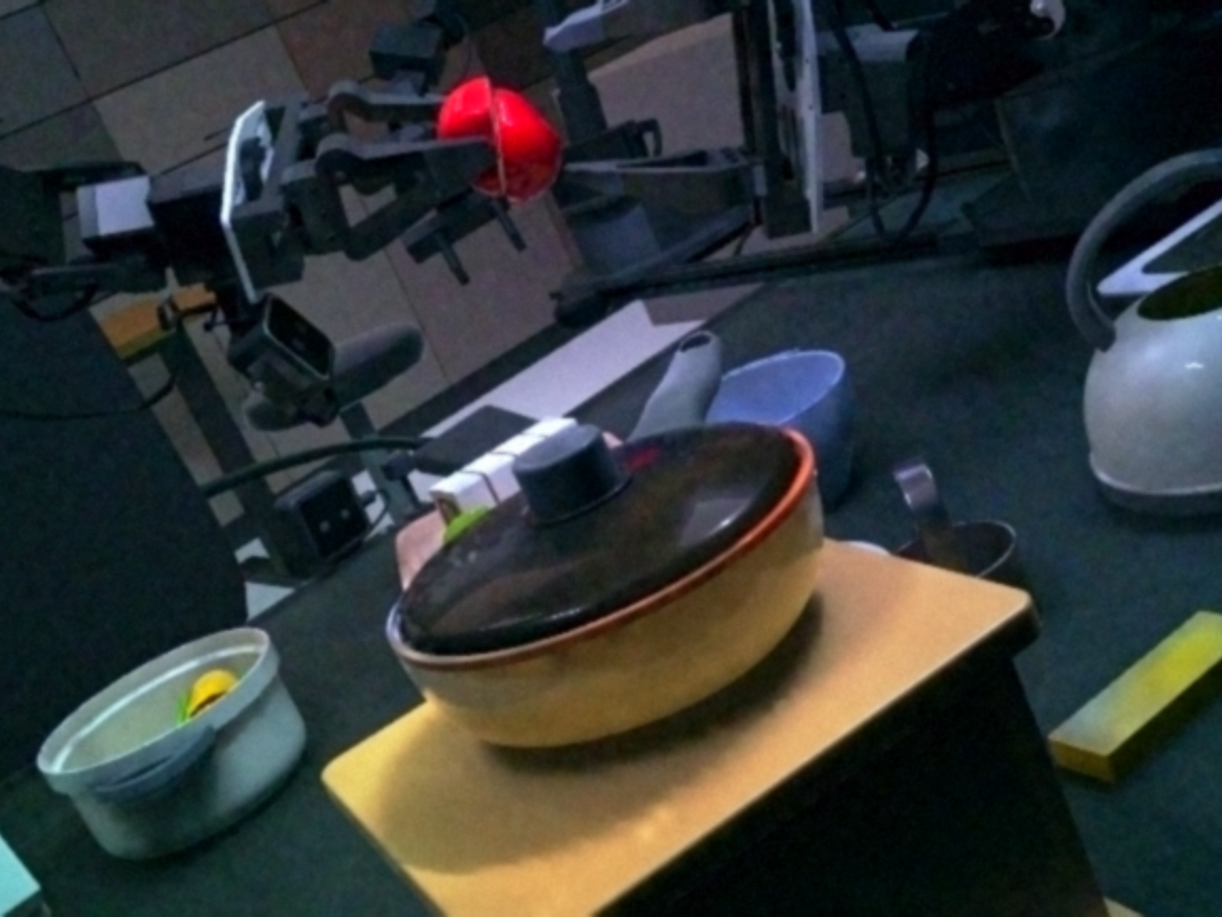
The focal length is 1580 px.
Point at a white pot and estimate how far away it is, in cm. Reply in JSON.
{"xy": [151, 807], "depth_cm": 70.0}
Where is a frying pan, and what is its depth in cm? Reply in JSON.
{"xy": [749, 610], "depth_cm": 37.1}
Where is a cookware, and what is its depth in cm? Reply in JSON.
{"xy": [612, 559], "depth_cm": 37.0}
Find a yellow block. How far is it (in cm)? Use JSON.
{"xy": [1104, 739], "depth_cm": 48.2}
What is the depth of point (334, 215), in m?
0.703
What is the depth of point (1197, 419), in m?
0.592
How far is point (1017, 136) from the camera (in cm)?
99.0
